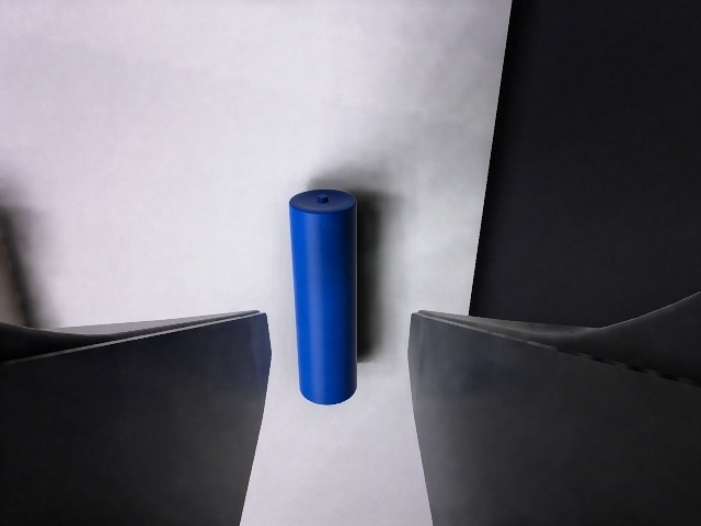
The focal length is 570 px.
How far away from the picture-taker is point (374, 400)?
0.152 meters

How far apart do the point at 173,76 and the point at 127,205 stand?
0.031 metres

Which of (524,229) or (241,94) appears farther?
(524,229)

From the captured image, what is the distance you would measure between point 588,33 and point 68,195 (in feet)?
0.382

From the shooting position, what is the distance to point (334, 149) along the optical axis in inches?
4.78

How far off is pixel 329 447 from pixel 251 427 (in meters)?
0.075

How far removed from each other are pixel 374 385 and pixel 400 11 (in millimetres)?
90

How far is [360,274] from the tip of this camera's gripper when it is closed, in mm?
31

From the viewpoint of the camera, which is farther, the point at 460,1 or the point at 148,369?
the point at 460,1

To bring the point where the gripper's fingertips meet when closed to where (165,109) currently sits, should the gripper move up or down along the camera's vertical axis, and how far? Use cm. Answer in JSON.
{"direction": "up", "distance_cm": 4.5}

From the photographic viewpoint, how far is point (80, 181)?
0.124 meters

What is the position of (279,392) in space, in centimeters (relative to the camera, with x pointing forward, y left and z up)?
(15.1, 1.9, -3.4)

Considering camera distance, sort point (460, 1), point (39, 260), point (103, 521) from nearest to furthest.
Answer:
point (103, 521), point (460, 1), point (39, 260)

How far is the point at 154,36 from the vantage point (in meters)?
0.111

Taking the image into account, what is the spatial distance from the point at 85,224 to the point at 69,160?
0.015 m

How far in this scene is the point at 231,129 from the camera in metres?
0.119

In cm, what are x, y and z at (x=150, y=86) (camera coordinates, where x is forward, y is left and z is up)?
(11.5, 4.1, 3.6)

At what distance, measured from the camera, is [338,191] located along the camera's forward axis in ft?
0.406

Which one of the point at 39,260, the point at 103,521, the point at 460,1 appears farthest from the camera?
the point at 39,260

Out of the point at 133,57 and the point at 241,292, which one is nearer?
the point at 133,57

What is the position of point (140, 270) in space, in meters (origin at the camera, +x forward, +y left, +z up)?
(0.134, 0.049, -0.002)

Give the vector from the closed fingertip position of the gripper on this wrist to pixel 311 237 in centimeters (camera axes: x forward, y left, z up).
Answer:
(0.9, 0.6, 1.8)

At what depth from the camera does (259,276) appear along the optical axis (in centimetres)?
13.5

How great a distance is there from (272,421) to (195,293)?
0.142 ft

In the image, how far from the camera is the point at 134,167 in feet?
0.402

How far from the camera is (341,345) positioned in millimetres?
128

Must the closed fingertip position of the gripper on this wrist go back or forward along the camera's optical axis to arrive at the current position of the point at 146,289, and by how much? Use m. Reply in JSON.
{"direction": "forward", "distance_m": 0.030}
